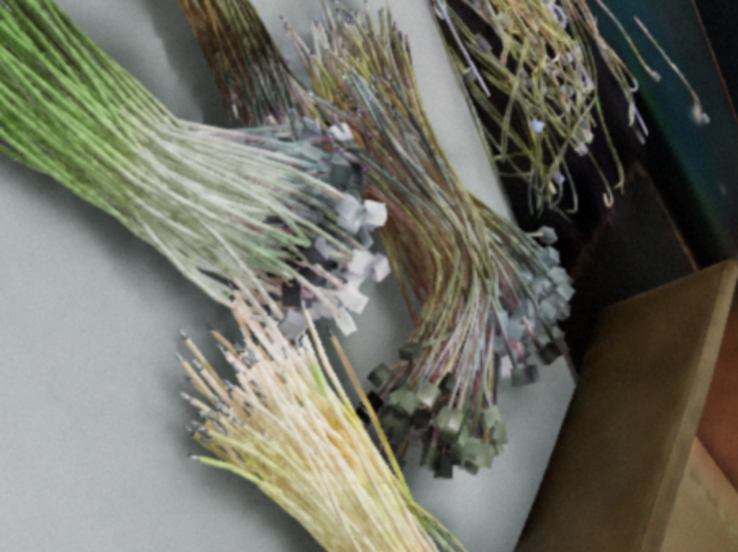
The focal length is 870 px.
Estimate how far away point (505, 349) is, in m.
0.244
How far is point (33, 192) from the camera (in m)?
0.190
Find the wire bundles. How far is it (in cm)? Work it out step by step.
Position in the image: (437, 215)
Edges: (400, 31), (496, 455)
Span in the image = sqrt((496 - 400)**2 + (455 - 31)**2) = 435 px
True span ~ 12.0 cm
Depth = focal length * true span / span in the image = 870 * 12.0 / 435 = 24.0 cm
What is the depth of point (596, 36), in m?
0.387
